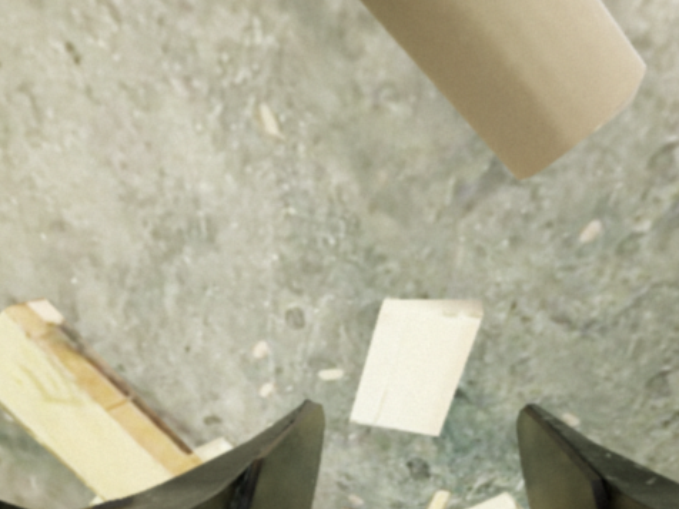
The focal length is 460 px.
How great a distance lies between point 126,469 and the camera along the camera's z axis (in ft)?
0.59

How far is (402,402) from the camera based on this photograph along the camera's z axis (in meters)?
0.15

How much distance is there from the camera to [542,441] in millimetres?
103

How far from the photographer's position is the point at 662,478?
2.72 inches

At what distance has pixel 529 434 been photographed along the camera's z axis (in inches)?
4.58

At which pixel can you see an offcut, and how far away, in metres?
[445,330], 0.144 metres

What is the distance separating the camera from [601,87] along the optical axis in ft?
0.33

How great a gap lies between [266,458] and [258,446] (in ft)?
0.04

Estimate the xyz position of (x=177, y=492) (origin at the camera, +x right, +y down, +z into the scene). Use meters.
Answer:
(-0.027, 0.042, 0.078)

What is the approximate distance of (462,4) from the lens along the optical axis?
10.6cm

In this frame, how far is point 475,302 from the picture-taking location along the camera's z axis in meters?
0.15

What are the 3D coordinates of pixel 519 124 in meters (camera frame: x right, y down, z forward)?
(0.044, -0.028, 0.110)
